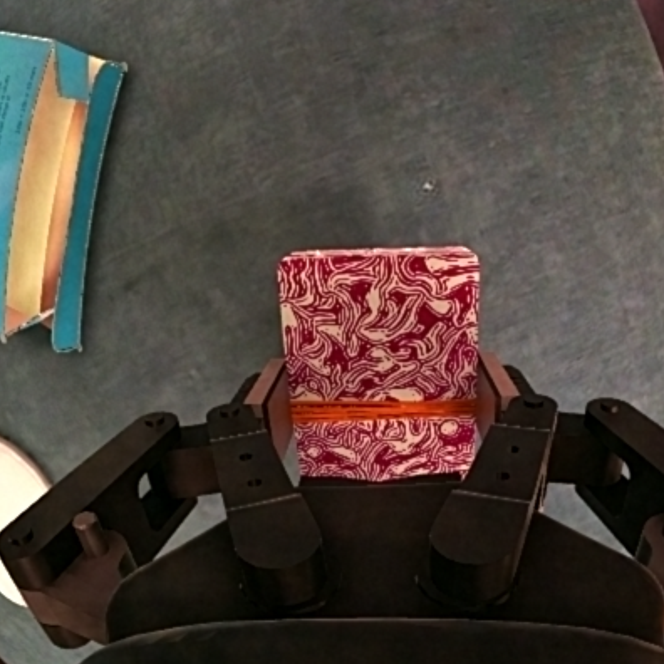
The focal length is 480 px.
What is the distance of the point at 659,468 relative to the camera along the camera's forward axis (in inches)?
2.87

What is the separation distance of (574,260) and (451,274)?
89mm

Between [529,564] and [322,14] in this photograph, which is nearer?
[529,564]

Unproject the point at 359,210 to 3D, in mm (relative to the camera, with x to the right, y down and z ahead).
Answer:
(11, -49, 190)

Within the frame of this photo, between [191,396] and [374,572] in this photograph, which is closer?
[374,572]

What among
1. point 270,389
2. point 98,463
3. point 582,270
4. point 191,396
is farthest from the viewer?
point 191,396

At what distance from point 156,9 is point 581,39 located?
18.9cm

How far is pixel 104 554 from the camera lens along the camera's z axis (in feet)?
0.251

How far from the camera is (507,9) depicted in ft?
0.513

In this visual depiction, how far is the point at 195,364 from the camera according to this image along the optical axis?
0.719 ft

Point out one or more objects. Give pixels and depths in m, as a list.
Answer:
- blue kitchen scale box (42, 109): 0.189 m

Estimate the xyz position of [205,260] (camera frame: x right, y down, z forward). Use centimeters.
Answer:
(-5.6, -3.0, 20.4)

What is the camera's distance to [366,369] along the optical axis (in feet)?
0.475

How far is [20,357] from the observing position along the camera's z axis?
0.233m

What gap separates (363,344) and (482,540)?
0.089m

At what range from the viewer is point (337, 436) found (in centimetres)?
15.3

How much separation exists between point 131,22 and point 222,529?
0.693 ft

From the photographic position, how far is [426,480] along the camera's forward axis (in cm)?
8.7
